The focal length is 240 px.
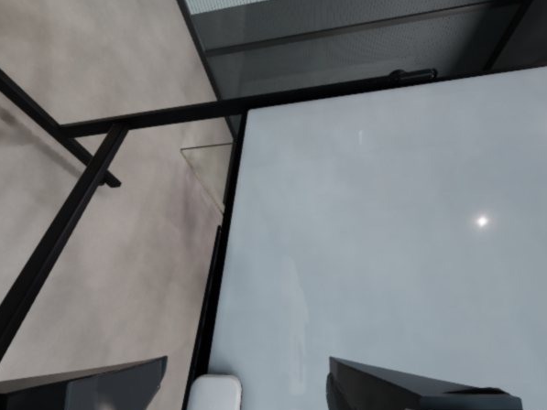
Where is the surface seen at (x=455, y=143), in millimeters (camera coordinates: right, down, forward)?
(345, -118, 454)

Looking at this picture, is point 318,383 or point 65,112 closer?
point 318,383

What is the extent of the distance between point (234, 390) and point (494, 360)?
29.5 centimetres

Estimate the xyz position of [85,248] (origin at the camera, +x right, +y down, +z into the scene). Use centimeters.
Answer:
(-69.7, 16.0, 89.7)

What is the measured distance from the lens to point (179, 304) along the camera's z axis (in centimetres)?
148.7

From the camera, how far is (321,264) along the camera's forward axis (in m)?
0.37

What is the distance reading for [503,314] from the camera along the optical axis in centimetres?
29.3

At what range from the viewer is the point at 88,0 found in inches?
38.92

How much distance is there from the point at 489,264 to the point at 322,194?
0.831 ft

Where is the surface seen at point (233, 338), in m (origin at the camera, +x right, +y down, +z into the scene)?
(-0.055, 0.182, 0.332)

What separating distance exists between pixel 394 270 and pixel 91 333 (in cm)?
107.8

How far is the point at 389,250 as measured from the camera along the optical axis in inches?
14.24

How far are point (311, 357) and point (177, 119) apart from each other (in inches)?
26.38

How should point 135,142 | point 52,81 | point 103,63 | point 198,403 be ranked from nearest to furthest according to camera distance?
point 198,403 → point 52,81 → point 103,63 → point 135,142

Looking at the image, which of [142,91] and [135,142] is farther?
[142,91]

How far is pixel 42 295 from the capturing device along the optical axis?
74.4 centimetres

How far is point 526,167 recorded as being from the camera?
1.310 feet

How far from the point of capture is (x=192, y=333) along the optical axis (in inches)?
63.94

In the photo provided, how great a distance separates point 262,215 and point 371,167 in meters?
0.23

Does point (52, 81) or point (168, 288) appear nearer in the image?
point (52, 81)

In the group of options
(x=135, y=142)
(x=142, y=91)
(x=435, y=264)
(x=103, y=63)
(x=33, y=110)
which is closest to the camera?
(x=435, y=264)

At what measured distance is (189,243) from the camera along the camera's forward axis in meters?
1.67

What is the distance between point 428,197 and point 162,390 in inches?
61.38
